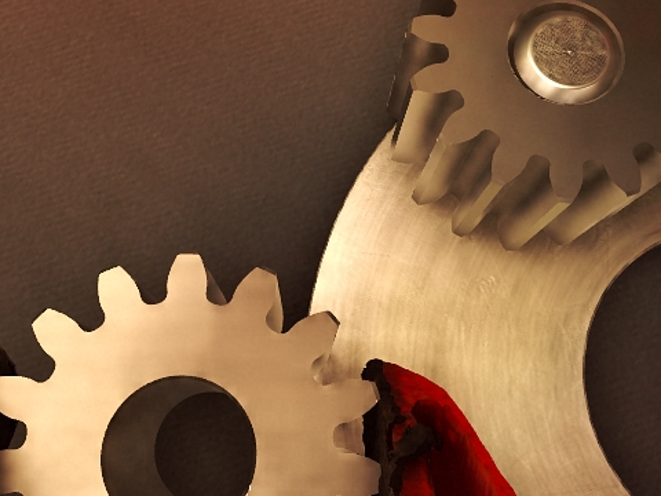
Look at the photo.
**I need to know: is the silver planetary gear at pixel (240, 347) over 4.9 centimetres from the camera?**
Yes.

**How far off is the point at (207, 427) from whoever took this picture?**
11.5 centimetres.

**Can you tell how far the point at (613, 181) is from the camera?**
9.3 centimetres.

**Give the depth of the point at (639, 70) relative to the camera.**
9.7 centimetres.

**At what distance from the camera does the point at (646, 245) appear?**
11.7 centimetres.

